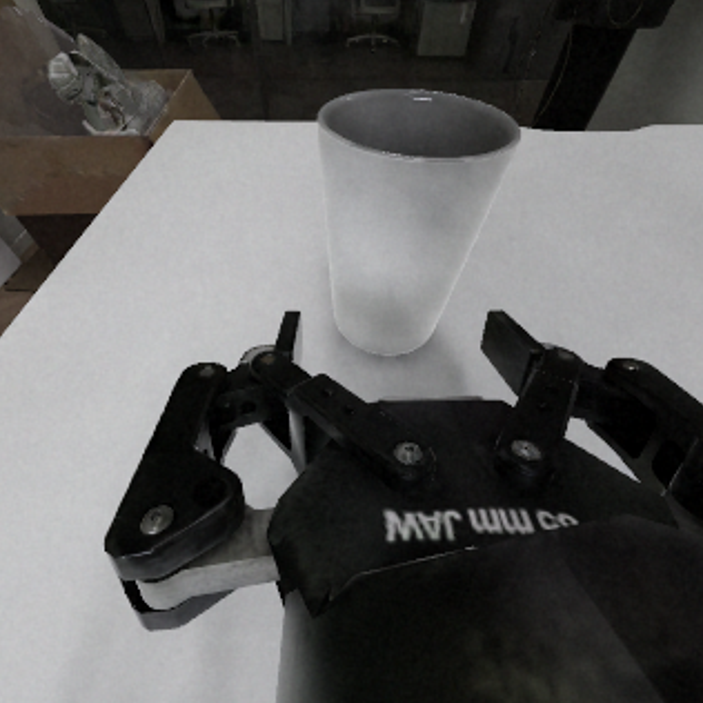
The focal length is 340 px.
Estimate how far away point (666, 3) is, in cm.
103.0
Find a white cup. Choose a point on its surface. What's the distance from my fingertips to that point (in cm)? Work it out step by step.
Where the fingertips would meet: pixel (390, 316), depth ≈ 17.2 cm
White cup: pixel (421, 192), depth ≈ 12.4 cm
Forward = object depth - fingertip depth = 12.4 - 17.2 = -4.8 cm
Right of the fingertips ≈ 0.5 cm
Down from the fingertips ≈ -4.6 cm
Straight-line distance = √(forward² + right² + down²) = √((-4.8)² + 0.5² + (-4.6)²) = 6.7 cm
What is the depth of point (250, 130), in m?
0.469
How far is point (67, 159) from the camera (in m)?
1.001
